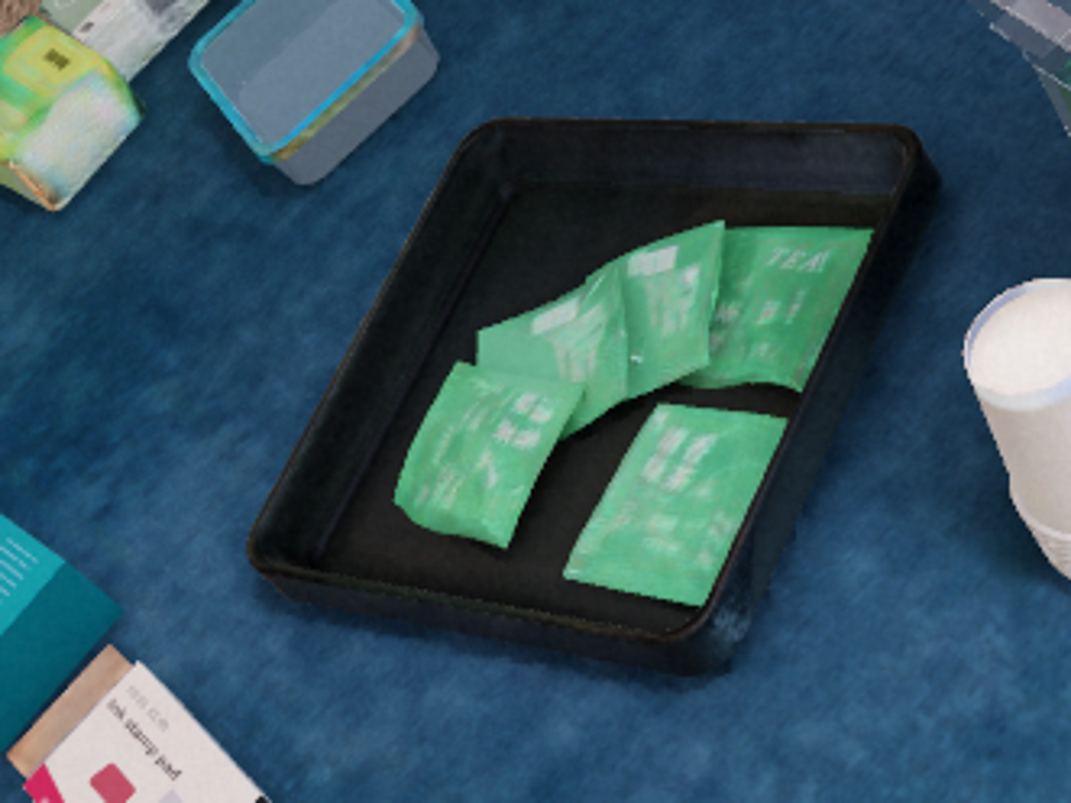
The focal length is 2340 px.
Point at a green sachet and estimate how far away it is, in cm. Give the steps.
Pixel: (477, 480)
Opposite edges: (440, 533), (519, 375)
Size in pixels = √((519 - 440)² + (533 - 375)²) = 177 px
True size ≈ 8.6 cm
Distance = focal length × true size / size in pixels = 2340 × 8.6 / 177 = 113.7 cm
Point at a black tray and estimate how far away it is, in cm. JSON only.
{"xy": [571, 221], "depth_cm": 118.3}
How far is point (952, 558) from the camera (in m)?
0.957
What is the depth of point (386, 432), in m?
1.175
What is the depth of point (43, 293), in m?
1.406
